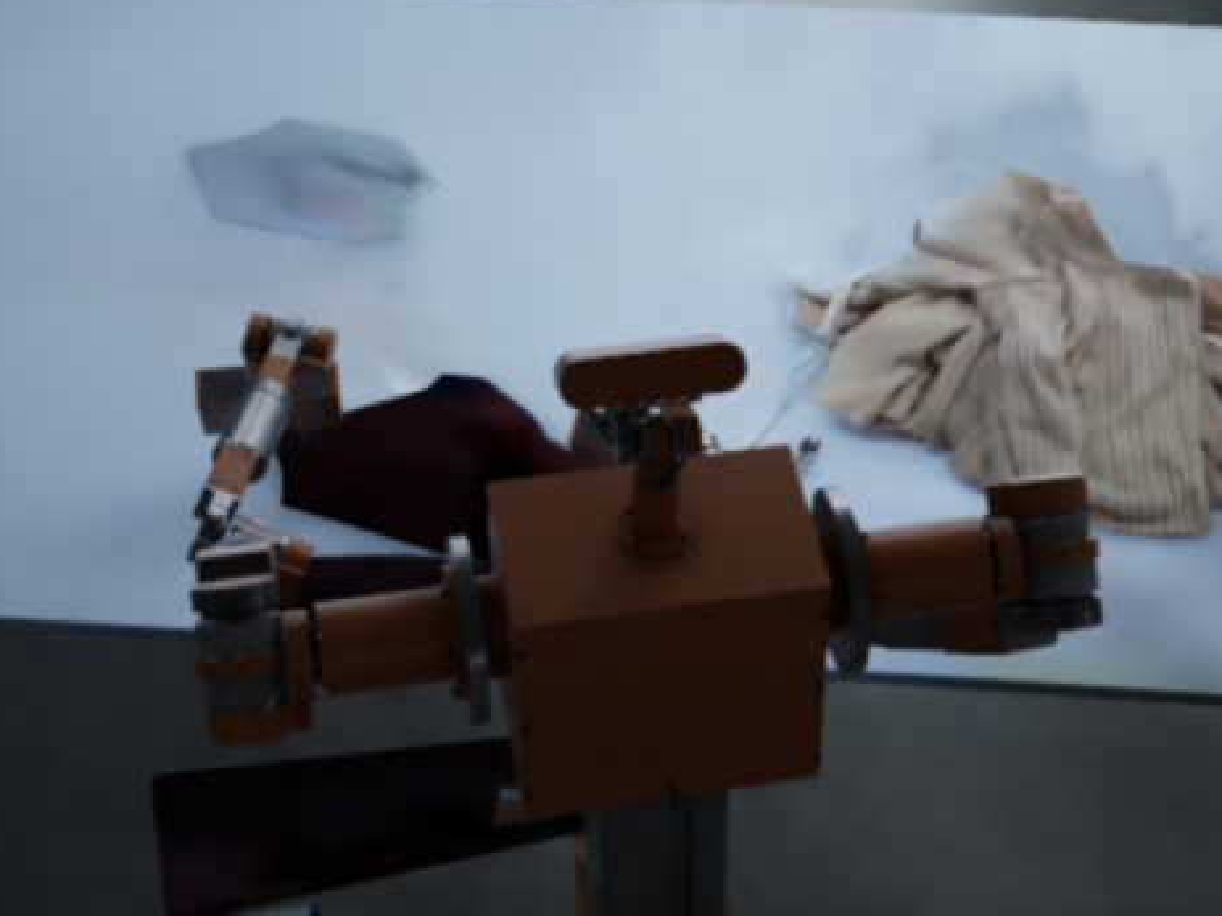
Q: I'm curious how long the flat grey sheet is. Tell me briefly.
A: A ruler laid along the flat grey sheet would read about 0.31 m.
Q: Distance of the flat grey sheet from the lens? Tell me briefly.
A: The range from the camera to the flat grey sheet is 3.62 m.
